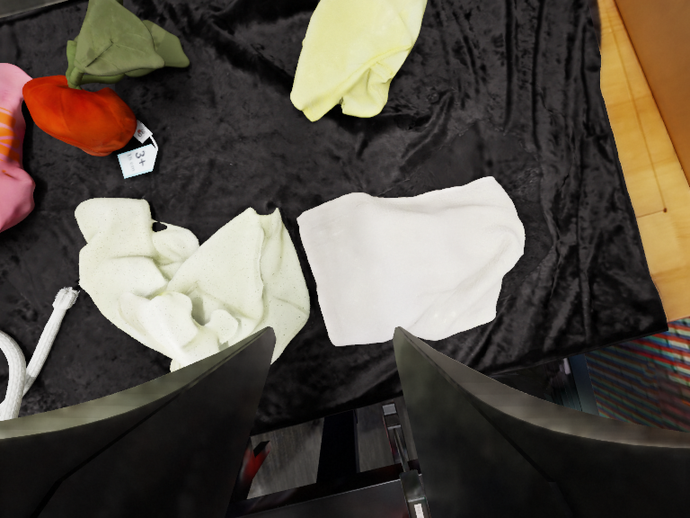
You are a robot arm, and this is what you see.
Edge to edge, how wide is the white cloth at <367, 270>, in millimetres? Answer: about 175 millimetres
How far is the pale crumpled cloth at <150, 304> from the pale yellow cloth at <327, 77>, in millimetres? Answer: about 316 millimetres
Please, the length of the white cloth at <367, 270>, in millimetres? Answer: about 250 millimetres
